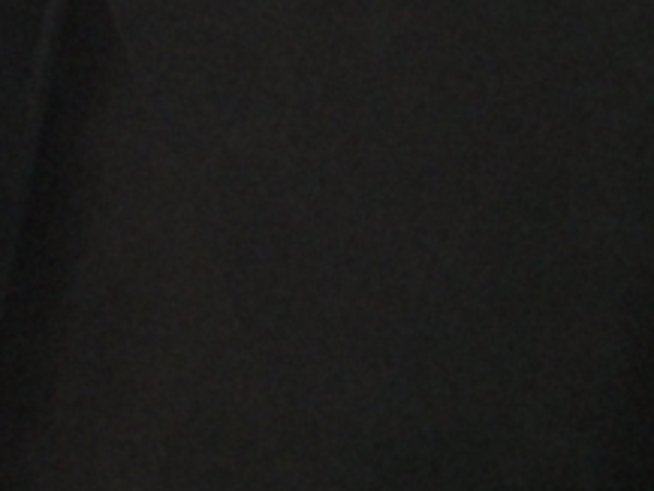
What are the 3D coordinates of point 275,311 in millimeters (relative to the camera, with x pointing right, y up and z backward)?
(-4, -5, -150)

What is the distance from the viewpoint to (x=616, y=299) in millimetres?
151

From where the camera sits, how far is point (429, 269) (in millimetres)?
148

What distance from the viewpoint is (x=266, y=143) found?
0.464ft

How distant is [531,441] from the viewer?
158 mm

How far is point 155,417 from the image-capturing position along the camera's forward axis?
154 mm

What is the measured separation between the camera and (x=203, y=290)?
0.148m

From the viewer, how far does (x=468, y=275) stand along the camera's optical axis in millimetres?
149

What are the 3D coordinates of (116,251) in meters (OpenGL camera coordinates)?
(-0.015, 0.000, -0.146)

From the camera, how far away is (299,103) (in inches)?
5.50

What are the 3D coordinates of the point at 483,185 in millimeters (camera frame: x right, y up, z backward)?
(11, 4, -145)

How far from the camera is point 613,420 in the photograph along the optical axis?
0.517 feet
